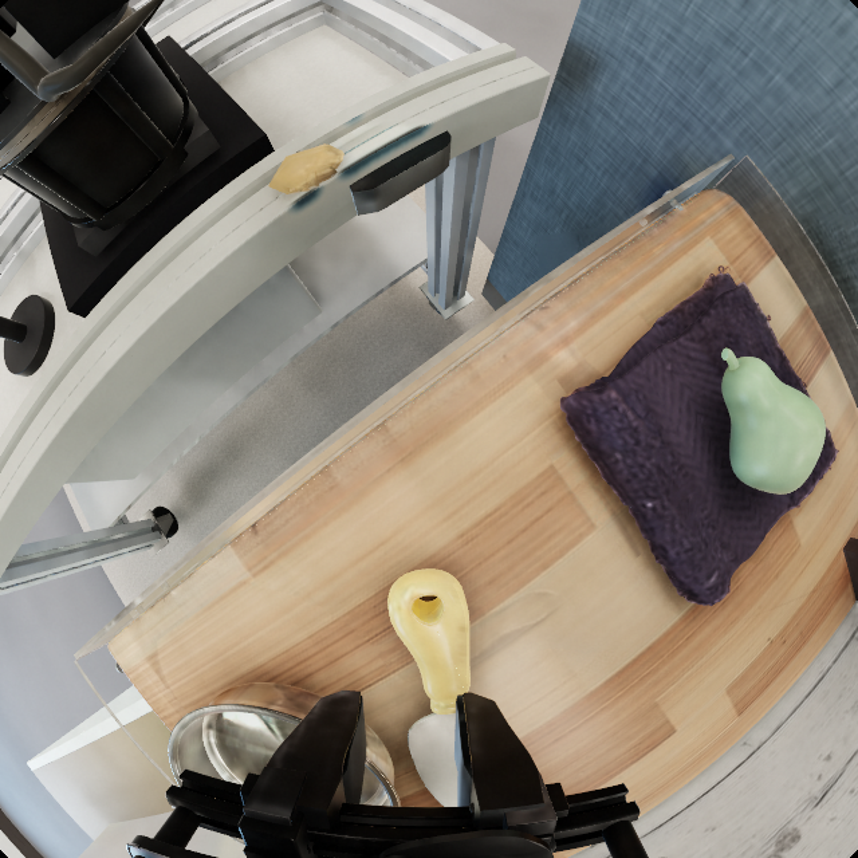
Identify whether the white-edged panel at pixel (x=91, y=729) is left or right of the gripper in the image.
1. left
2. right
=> 1
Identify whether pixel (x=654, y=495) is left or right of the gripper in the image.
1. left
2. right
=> 2
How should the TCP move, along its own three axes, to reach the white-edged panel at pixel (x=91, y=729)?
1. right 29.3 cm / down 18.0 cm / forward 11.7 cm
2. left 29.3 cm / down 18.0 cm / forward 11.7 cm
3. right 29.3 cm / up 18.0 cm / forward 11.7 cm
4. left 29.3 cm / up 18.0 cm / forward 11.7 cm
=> 2
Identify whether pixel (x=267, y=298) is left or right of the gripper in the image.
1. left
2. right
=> 1
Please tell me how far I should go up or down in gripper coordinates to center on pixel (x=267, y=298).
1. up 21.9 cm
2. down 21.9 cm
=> 1
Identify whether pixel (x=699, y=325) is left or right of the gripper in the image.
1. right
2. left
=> 1
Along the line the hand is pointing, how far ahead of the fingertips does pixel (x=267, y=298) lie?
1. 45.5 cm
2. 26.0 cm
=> 2
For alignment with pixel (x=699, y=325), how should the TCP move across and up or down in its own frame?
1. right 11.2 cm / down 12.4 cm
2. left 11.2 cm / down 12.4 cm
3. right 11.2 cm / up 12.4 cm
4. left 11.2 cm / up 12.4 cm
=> 3
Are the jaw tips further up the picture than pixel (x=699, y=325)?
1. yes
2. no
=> 2
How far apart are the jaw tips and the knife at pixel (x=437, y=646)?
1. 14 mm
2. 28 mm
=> 2
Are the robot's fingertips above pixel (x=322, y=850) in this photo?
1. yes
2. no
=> 1
